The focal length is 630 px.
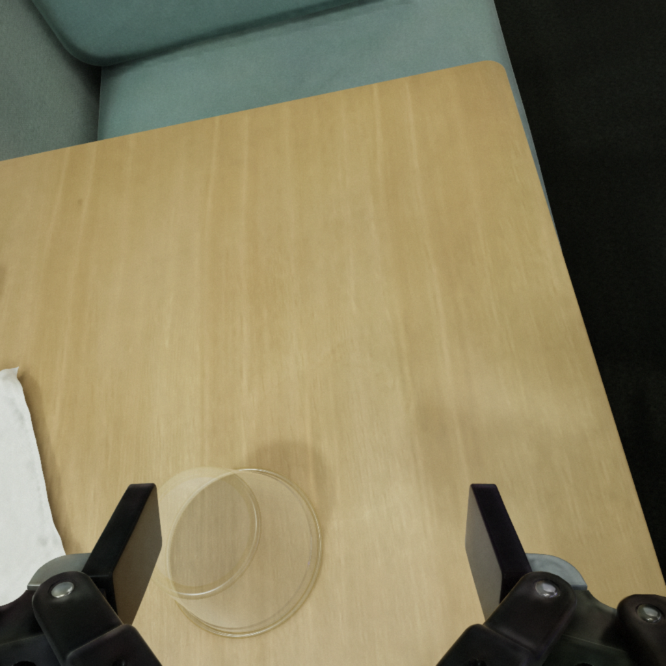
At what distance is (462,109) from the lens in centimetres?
46.3

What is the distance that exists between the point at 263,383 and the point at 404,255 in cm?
12.5

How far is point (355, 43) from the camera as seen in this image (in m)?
0.925

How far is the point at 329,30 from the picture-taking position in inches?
37.25

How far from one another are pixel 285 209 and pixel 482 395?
0.633ft

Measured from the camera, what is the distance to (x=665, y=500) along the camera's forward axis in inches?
39.51

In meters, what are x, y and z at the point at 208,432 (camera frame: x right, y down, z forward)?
(-0.076, 0.061, 0.389)

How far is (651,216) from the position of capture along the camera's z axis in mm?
1219

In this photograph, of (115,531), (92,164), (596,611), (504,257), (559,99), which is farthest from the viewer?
(559,99)

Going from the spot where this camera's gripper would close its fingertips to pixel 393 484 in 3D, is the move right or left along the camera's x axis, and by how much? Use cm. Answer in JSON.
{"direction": "right", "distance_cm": 4.0}

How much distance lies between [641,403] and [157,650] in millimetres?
962

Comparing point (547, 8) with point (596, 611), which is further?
point (547, 8)

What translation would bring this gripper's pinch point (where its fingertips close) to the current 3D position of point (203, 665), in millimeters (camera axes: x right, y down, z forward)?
(-62, 129, 143)

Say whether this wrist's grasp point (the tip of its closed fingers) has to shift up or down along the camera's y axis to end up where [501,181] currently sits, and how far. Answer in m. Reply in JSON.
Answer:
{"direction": "up", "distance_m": 0.148}

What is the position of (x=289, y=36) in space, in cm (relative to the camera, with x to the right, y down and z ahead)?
(-6.5, -44.8, 95.6)

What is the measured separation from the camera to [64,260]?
1.536 feet

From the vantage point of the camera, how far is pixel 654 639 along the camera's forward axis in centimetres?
11.8

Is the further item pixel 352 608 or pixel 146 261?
pixel 146 261

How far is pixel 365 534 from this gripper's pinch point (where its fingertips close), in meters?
0.172

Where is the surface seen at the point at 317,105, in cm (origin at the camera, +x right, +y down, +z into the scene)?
(-1.2, -17.6, 49.0)

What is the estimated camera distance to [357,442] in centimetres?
36.9

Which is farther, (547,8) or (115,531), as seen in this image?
(547,8)

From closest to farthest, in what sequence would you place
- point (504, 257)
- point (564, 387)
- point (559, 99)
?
point (564, 387), point (504, 257), point (559, 99)

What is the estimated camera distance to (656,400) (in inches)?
42.17

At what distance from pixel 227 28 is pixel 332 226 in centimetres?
64.3

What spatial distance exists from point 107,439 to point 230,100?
2.190 ft

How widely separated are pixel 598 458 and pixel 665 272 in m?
0.964
